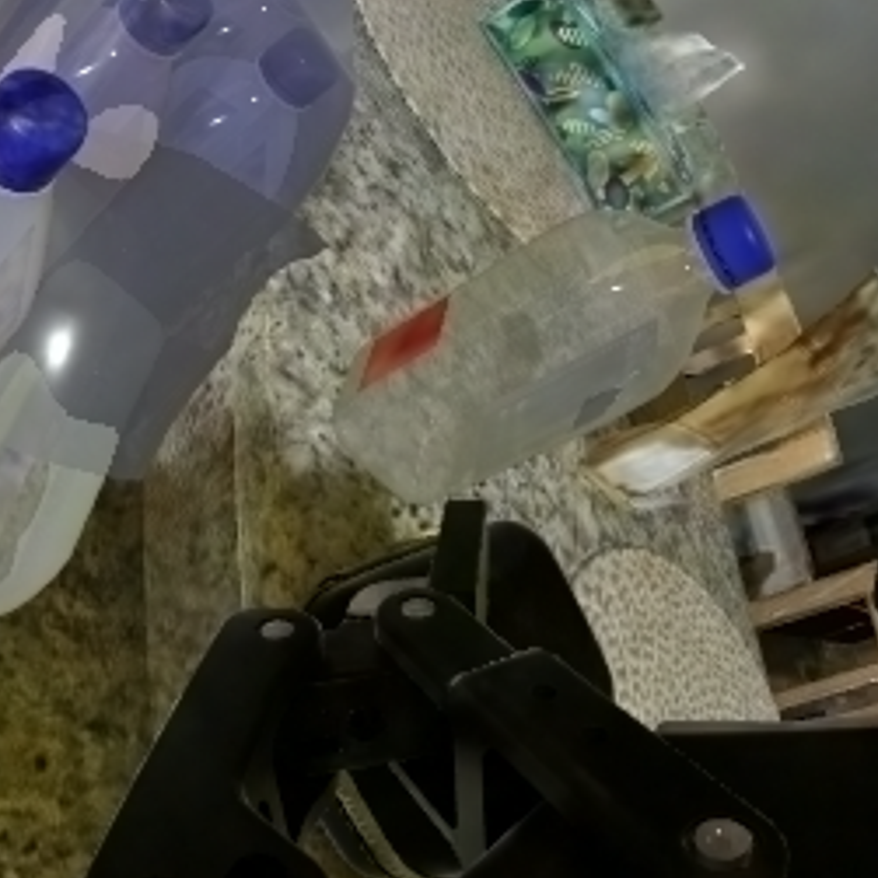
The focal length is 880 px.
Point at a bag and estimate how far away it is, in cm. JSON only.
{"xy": [862, 358], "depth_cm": 52.9}
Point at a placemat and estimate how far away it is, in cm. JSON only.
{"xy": [428, 40], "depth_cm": 56.9}
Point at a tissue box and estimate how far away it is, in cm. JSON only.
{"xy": [557, 43], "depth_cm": 67.5}
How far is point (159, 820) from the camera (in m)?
0.07
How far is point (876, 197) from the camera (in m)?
1.34
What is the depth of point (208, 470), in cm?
35.9
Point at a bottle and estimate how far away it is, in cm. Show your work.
Location: (404, 418)
Opposite edges: (485, 269), (570, 440)
Size in the image = √((570 − 485)² + (440 − 269)²) = 191 px
Real size ≈ 7.4 cm
Depth = focal length × real size / size in the image = 880 × 7.4 / 191 = 34.1 cm
